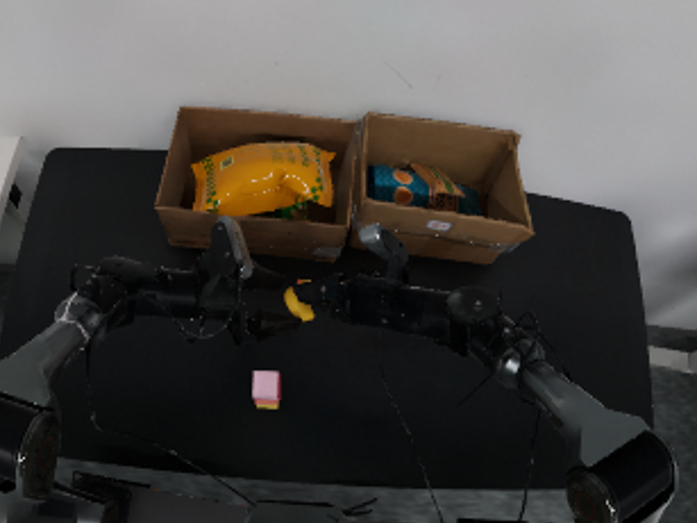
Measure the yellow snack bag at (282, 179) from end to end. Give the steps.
Real size ≈ 21.4 cm
Edge pixels: (197, 179), (331, 179)
Apparent size = 331 - 197 = 134 px
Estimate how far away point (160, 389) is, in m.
0.891
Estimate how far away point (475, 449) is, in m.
0.915
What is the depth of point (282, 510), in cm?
95.2
